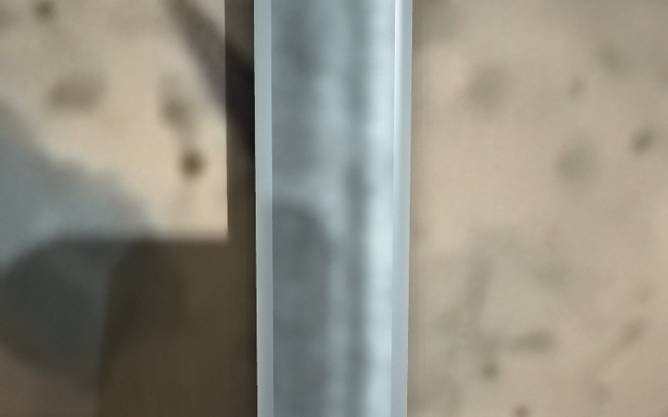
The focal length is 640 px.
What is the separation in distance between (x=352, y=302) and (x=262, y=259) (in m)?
0.01

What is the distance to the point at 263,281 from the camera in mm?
83

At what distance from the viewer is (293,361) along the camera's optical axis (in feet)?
0.27

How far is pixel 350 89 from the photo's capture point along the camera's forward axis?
0.262 ft

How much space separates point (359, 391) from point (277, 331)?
13mm

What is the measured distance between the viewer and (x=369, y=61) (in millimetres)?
80

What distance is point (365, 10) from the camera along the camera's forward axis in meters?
0.08

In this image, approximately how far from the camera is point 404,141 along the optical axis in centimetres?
8.1

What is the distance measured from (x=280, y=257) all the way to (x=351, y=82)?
0.02 metres

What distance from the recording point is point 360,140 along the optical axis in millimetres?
81

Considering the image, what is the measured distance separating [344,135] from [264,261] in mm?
19

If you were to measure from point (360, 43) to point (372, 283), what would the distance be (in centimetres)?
3.0

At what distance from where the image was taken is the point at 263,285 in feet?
0.27

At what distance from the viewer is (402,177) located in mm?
81

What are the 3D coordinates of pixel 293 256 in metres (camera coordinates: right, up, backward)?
(-0.005, -0.006, -0.082)

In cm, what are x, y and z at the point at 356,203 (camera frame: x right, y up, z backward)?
(0.3, 0.1, -8.1)

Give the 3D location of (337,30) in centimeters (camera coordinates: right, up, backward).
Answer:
(0.0, 2.2, -7.9)
